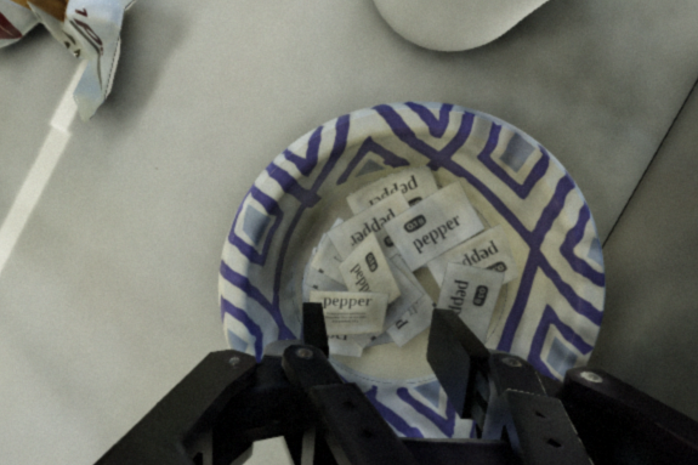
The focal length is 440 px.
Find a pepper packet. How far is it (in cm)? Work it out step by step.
Position in the image: (363, 270)
Edges: (344, 283), (388, 263)
Size in the image = √((388 − 344)² + (283 − 263)²) = 48 px
Actual size ≈ 2.1 cm
Depth = focal length × actual size ÷ size in the image = 440 × 2.1 ÷ 48 = 19.2 cm
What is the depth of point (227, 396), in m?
0.10
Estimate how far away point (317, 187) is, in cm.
18.5
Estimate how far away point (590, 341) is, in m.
0.17
